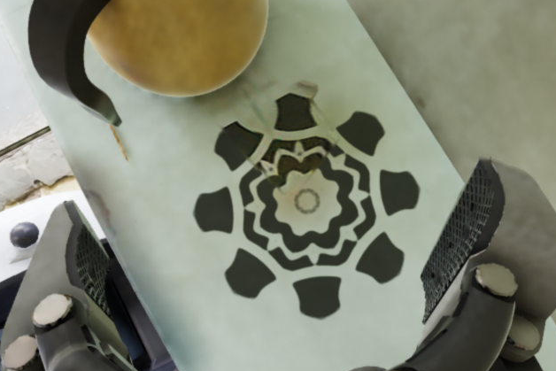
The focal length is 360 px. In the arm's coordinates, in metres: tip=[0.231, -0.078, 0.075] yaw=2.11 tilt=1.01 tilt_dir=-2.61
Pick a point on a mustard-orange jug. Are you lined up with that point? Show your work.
Mustard-orange jug: at (178, 24)
Spot straight below the gripper: (278, 212)
Gap right in the picture ≈ -0.049 m
Gap up in the picture ≈ 0.098 m
Picture right, in the arm's axes = (cos(yaw), sin(yaw)) = (cos(2.11), sin(2.11)) = (-0.513, 0.858)
Picture up, in the arm's axes = (-sin(yaw), cos(yaw)) = (-0.858, -0.513)
Move = gap right × picture right + gap up × picture up = -0.049 × (-0.513, 0.858) + 0.098 × (-0.858, -0.513) = (-0.059, -0.092) m
Goal = tip + move = (0.231, -0.078) + (-0.059, -0.092) = (0.172, -0.170) m
Length of the move = √((-0.059)² + (-0.092)²) = 0.109 m
Lined up (within 0.02 m)? 0.109 ≥ 0.02, so no
